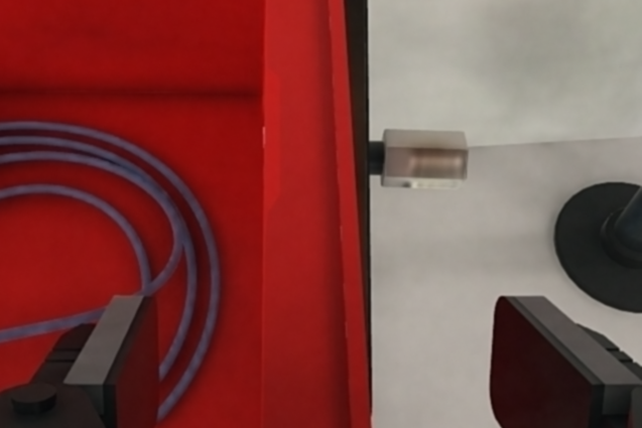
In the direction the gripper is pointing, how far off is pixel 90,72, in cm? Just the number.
17.3
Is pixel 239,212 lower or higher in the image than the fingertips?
higher
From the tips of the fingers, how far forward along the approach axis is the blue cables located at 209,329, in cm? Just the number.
11.2
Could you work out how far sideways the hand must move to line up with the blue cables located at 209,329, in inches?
1.1 left
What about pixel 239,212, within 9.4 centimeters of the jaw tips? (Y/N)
N
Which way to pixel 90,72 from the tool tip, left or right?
left
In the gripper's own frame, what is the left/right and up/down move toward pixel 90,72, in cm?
7.4 left, 4.0 up
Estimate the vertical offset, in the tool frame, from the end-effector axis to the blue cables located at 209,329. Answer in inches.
1.5 down
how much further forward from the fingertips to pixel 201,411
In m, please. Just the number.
0.098
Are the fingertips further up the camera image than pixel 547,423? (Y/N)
Y
